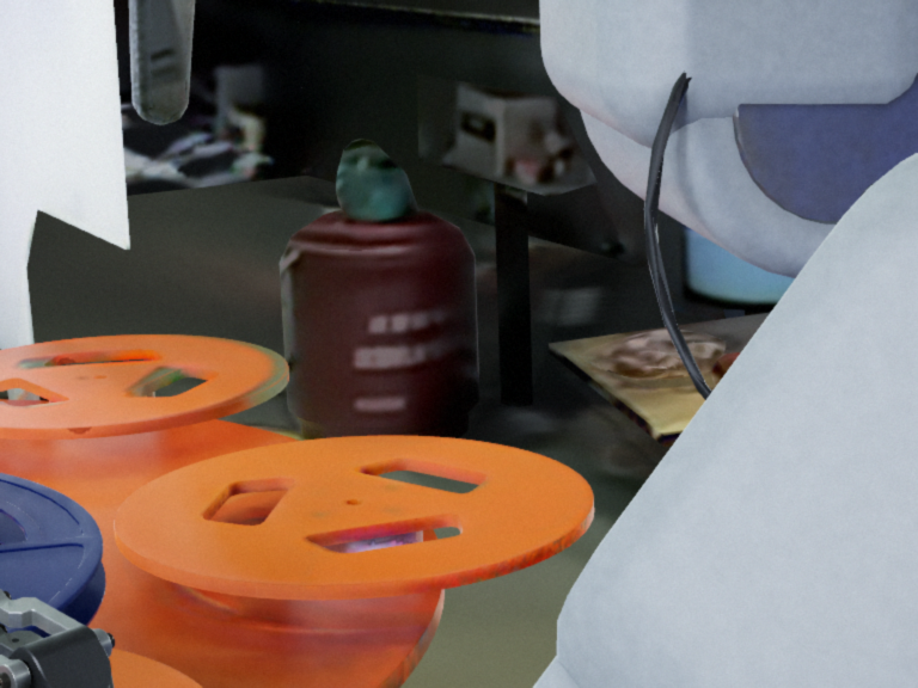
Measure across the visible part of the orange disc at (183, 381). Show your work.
Real size ≈ 19.4 cm
Edges: (27, 391), (289, 375)
Size in pixels = √((289 - 27)² + (391 - 375)²) = 262 px
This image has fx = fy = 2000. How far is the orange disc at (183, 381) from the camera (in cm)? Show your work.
Depth = focal length × real size / size in pixels = 2000 × 19.4 / 262 = 148.1 cm
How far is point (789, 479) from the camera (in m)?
0.45
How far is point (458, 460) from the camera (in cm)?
124.5
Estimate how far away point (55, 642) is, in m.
0.61
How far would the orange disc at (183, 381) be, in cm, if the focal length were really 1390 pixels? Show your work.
Depth = focal length × real size / size in pixels = 1390 × 19.4 / 262 = 102.9 cm
